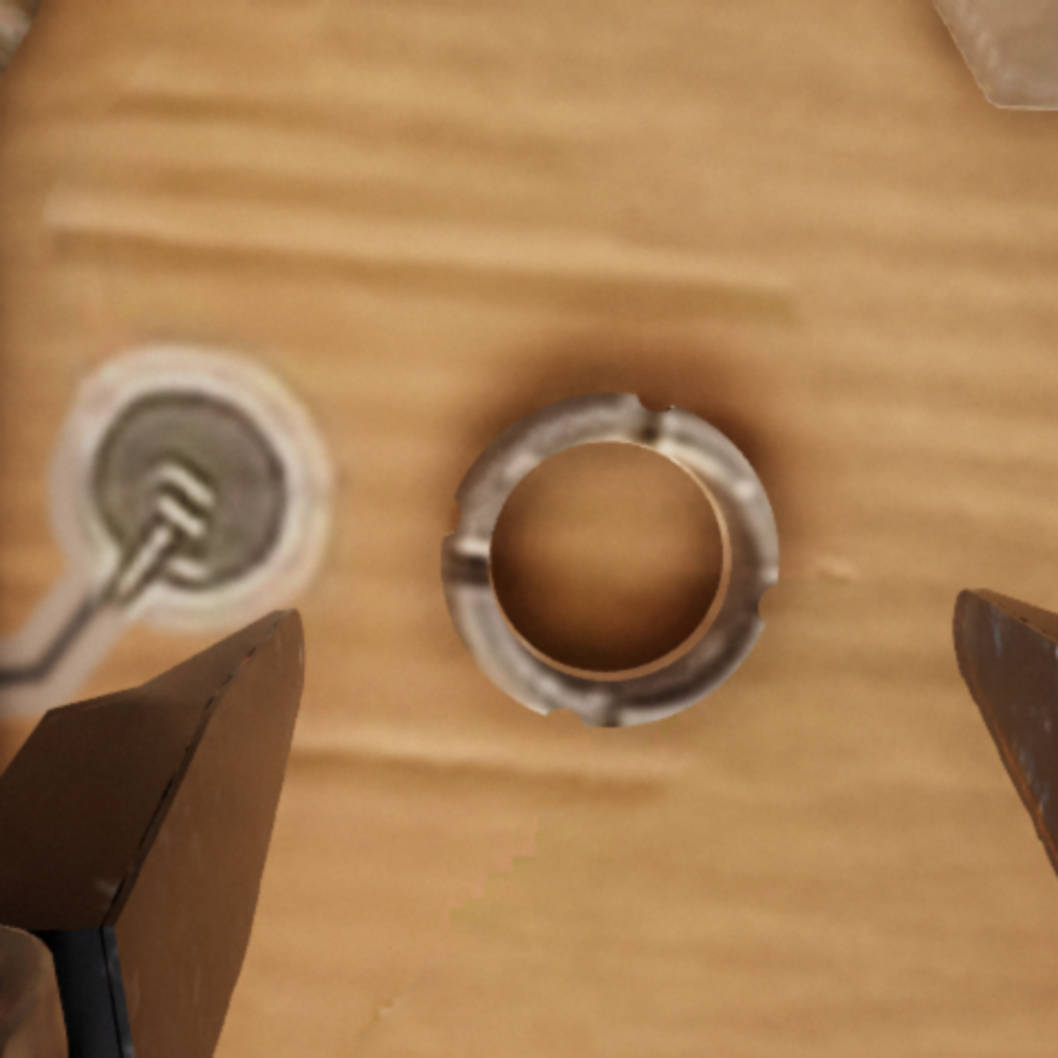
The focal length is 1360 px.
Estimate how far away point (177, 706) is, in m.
0.095
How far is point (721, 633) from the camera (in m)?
0.157
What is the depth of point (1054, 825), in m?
0.106
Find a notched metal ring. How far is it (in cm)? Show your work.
Position in the image: (560, 426)
Edges: (461, 519), (760, 601)
Span in pixels = √((760 - 461)² + (601 - 519)²) = 310 px
True span ≈ 3.6 cm
Depth = focal length · true span / span in pixels = 1360 · 3.6 / 310 = 15.8 cm
